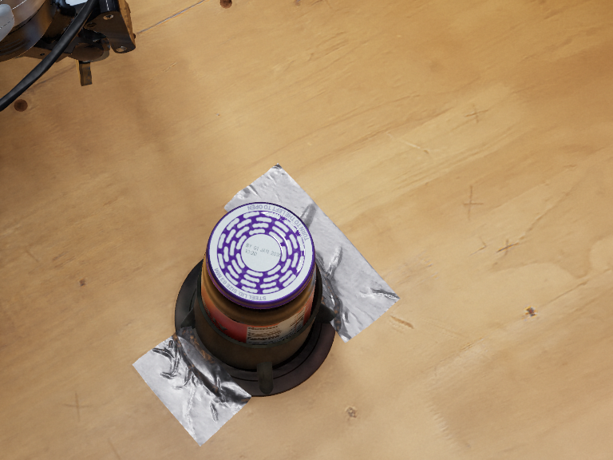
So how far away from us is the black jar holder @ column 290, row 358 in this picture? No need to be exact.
roughly 157cm
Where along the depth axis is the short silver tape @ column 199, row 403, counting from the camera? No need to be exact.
roughly 156cm
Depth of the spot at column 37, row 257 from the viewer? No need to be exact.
roughly 159cm
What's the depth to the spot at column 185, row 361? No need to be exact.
roughly 157cm
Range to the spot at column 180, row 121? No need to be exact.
roughly 162cm
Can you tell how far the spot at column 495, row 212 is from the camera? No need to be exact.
roughly 161cm
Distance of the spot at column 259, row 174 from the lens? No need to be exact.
roughly 161cm
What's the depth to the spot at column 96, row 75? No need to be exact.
roughly 163cm
